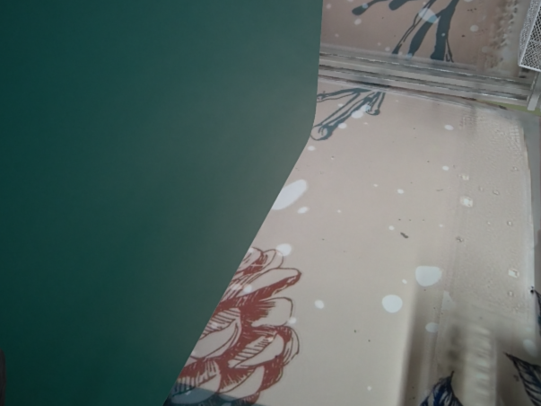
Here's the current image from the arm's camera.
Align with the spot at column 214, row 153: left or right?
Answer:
left
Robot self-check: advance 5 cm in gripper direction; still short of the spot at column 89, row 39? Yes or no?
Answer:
yes
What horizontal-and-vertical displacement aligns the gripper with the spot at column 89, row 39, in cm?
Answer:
left by 5.1 cm, up by 5.7 cm
